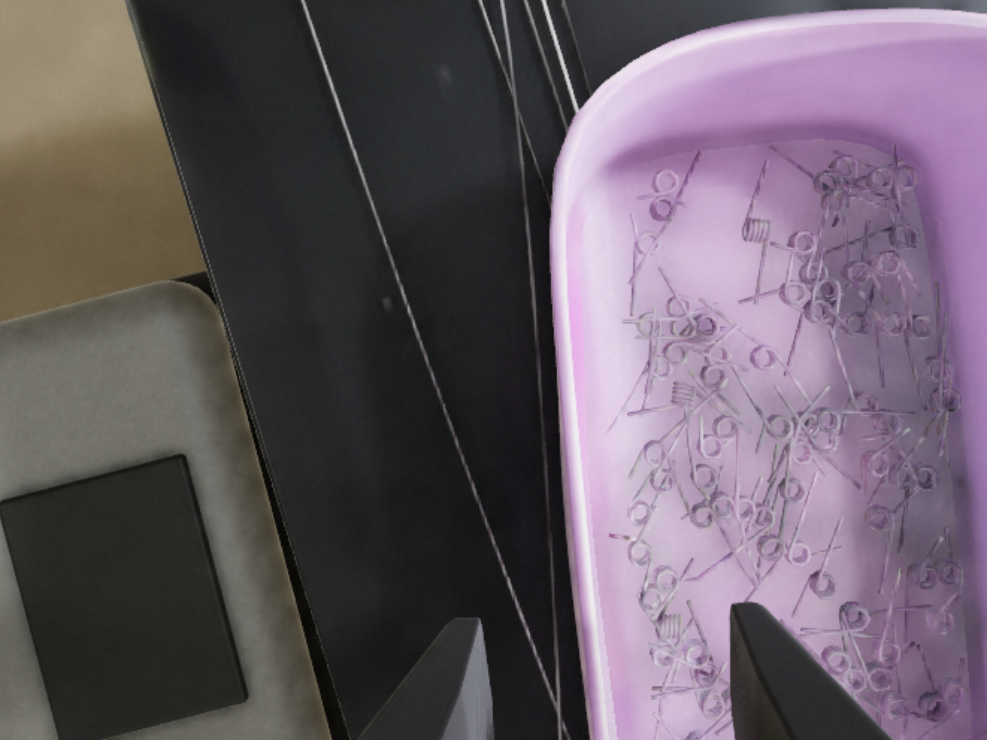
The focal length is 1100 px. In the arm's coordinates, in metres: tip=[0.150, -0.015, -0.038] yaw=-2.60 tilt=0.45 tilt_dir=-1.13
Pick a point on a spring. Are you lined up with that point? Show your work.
Spring: pixel (868, 518)
Spot straight below the gripper: (583, 532)
Gap right in the image ≈ 0.045 m
Gap up in the image ≈ 0.000 m
Image right, in the arm's axes = (cos(yaw), sin(yaw)) = (cos(-2.60), sin(-2.60)) = (-0.857, -0.516)
Image up, in the arm's axes = (-sin(yaw), cos(yaw)) = (0.516, -0.857)
Move = gap right × image right + gap up × image up = 0.045 × (-0.857, -0.516) + 0.000 × (0.516, -0.857) = (-0.039, -0.023) m
New position = tip + move = (0.150, -0.015) + (-0.039, -0.023) = (0.111, -0.038) m
Length of the move = √((-0.039)² + (-0.023)²) = 0.045 m
Lined up (within 0.02 m)? 0.045 ≥ 0.02, so no
